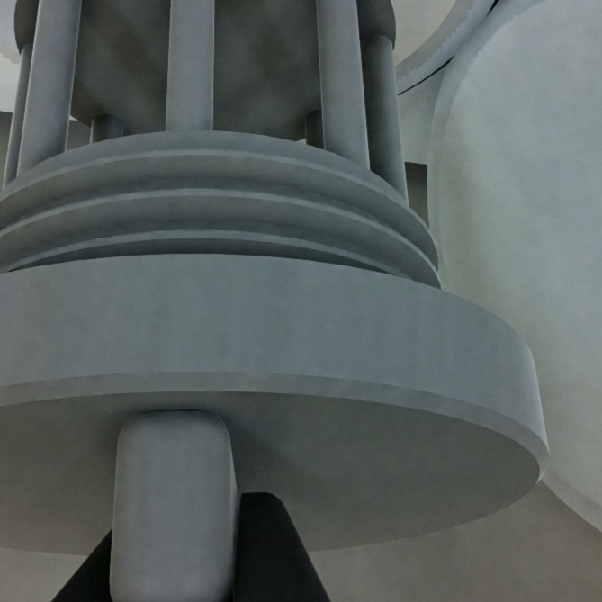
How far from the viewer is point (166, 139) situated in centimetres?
7.9

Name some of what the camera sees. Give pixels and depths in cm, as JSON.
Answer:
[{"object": "gray drain filter", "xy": [228, 296], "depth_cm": 6.2}]

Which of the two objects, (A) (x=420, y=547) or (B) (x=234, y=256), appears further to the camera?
(A) (x=420, y=547)

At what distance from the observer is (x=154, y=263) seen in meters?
0.063

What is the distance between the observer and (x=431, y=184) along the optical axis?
20.7cm

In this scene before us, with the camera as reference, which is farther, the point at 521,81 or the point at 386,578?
the point at 386,578

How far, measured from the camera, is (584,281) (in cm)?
16.5

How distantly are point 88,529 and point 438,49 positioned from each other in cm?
12.6

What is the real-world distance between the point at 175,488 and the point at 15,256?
3.0cm

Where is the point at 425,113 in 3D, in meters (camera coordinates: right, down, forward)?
(0.029, -0.043, 0.210)

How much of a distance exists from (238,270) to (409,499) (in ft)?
0.128

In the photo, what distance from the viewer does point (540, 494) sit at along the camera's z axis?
238 millimetres

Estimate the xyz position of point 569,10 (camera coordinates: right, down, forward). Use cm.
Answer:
(4.5, -4.9, 15.2)

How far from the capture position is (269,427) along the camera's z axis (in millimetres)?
68

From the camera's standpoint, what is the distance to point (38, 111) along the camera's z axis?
88mm

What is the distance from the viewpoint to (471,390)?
6.9 centimetres

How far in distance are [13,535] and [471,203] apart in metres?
0.121

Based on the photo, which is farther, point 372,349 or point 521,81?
point 521,81
